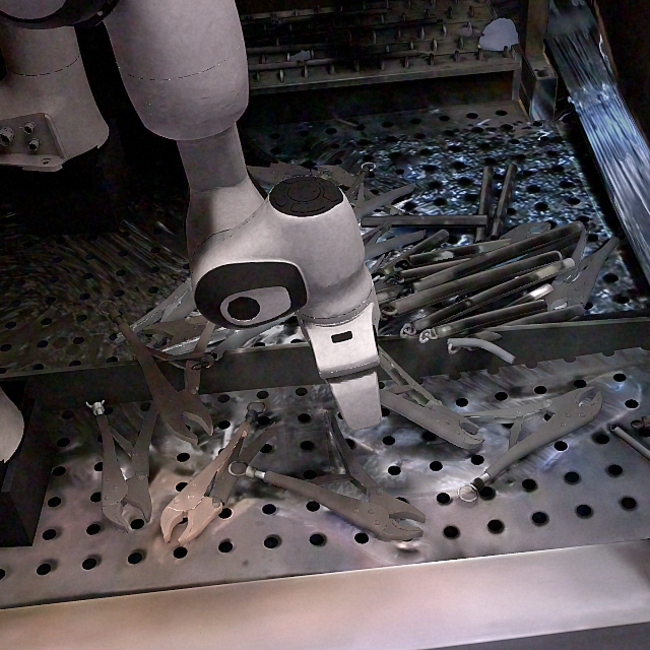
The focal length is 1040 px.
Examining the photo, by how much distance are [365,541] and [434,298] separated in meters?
0.330

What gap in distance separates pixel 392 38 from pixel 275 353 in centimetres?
85.5

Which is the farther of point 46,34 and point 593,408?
point 46,34

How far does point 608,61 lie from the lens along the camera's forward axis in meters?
1.761

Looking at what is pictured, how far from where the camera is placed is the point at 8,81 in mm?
1545

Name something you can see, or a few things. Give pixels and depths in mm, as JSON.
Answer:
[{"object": "open grey pliers", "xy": [451, 419], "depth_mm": 1268}, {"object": "heaped pliers", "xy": [199, 510], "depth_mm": 1211}]

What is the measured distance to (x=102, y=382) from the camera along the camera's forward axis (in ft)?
4.442

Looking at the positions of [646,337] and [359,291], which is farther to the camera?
[646,337]

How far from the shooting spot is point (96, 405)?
1.359 metres

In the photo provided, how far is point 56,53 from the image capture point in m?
1.502

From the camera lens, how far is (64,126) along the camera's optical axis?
5.127 feet

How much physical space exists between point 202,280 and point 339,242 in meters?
0.139

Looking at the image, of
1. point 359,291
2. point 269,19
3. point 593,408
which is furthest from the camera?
point 269,19

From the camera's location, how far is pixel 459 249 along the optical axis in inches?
59.84

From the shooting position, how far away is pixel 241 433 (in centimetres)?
130.3

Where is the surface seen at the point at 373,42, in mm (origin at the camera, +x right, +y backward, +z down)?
(90, -1942, -527)

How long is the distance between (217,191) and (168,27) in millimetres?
278

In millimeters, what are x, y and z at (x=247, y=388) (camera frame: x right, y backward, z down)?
(-103, -1387, 84)
